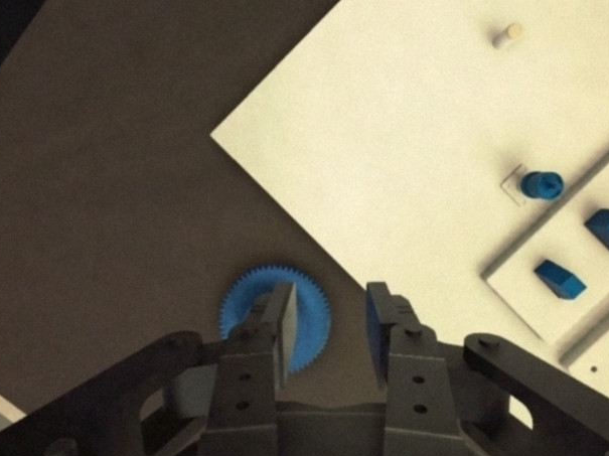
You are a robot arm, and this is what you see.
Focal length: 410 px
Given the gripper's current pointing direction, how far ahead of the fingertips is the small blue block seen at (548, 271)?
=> about 6.4 cm
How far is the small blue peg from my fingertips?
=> about 12.6 cm
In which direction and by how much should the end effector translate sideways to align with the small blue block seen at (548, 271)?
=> right: 11.1 cm
